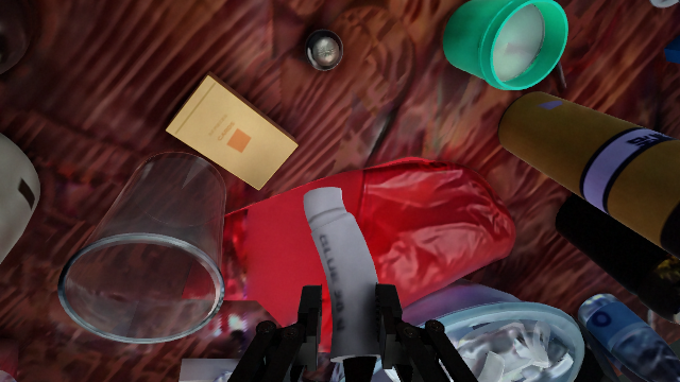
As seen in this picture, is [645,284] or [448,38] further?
[645,284]

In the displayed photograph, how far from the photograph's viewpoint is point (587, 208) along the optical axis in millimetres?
405

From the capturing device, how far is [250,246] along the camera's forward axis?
0.339 metres

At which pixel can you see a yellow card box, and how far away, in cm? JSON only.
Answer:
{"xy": [214, 111], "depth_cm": 26.1}

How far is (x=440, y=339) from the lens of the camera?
0.401ft

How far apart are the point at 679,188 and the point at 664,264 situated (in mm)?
179

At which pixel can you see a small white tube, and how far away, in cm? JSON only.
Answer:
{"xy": [350, 313], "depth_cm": 14.8}

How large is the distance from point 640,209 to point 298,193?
10.30 inches

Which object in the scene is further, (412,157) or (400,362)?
(412,157)

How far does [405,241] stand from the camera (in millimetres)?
333

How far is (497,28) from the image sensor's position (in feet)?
0.744

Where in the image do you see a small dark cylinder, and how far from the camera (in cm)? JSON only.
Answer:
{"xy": [322, 50], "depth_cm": 26.0}

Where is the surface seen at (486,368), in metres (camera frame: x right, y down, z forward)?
(0.159, 0.194, 0.372)

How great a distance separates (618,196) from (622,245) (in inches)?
6.95

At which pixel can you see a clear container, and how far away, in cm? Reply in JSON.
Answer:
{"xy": [166, 292], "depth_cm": 25.5}

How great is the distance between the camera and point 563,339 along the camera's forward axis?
40.4 cm

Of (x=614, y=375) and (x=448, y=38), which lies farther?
(x=614, y=375)

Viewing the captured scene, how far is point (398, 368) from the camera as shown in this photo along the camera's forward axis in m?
0.128

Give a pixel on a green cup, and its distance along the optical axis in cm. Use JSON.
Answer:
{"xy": [509, 63], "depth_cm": 26.4}

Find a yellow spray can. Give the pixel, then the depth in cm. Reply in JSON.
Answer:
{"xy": [635, 178], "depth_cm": 22.5}

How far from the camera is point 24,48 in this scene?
0.226 metres

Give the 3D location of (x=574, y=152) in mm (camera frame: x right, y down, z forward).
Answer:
(183, -30, 267)

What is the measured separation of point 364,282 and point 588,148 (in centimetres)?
21.7
